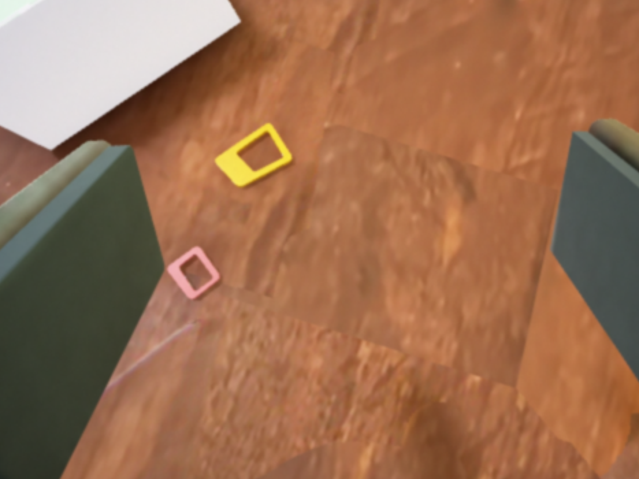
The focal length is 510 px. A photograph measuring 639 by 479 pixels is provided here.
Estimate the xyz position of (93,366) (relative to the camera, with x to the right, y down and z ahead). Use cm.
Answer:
(-2.6, 1.5, 6.1)

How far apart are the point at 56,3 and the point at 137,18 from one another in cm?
2.8

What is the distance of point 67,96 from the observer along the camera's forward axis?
19.2 cm

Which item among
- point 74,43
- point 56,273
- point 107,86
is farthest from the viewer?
point 107,86

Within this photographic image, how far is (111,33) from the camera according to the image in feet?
0.60

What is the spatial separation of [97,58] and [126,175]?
137 mm

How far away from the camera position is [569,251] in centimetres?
7.4

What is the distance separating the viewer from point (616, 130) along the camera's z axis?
66 millimetres

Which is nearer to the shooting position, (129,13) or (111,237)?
(111,237)

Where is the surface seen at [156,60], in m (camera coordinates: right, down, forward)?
(-0.063, -0.070, 0.206)

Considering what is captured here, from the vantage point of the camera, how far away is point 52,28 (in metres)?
0.17

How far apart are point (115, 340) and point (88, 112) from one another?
16.3 cm

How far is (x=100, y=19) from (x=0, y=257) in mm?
153

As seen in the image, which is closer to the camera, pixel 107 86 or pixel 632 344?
pixel 632 344

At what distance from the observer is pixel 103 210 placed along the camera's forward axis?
0.07 metres

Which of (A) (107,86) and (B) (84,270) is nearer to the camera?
(B) (84,270)

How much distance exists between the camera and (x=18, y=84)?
0.575 ft

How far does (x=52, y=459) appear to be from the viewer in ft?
0.17

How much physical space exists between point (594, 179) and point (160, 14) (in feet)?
0.57

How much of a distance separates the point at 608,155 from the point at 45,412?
0.07 m

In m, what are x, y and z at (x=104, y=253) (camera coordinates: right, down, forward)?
(-0.026, 0.002, 0.065)

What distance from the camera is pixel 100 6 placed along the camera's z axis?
0.17 metres

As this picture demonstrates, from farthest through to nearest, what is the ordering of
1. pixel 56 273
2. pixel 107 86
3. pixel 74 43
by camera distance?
pixel 107 86 > pixel 74 43 > pixel 56 273
